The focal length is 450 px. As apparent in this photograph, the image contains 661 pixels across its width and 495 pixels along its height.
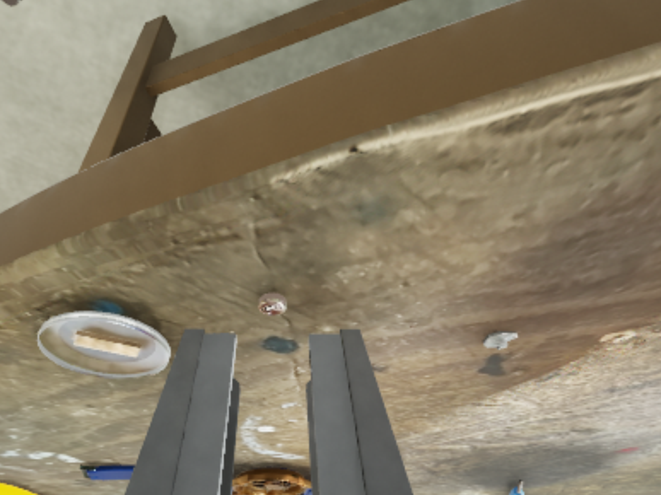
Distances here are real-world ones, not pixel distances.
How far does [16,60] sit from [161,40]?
418 mm

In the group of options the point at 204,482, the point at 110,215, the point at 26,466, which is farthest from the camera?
the point at 26,466

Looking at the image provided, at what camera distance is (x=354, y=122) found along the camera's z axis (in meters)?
0.086

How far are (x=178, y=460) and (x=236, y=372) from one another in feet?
0.223

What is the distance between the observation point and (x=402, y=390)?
6.40 inches

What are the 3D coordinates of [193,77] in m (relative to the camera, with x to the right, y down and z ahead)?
(-0.255, -0.312, 0.795)

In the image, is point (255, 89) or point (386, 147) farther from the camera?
point (255, 89)

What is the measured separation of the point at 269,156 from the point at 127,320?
2.32 inches

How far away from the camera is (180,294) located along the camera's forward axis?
110 millimetres

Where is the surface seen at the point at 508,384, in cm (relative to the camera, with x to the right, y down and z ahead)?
(6.0, 4.8, 16.4)

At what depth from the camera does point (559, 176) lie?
9.1 centimetres

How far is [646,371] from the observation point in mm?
164

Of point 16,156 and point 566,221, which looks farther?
point 16,156

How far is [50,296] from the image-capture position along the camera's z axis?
4.25 inches

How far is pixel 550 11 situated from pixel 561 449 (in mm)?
205

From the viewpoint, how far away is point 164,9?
0.980 meters

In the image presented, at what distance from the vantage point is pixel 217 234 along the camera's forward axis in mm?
95
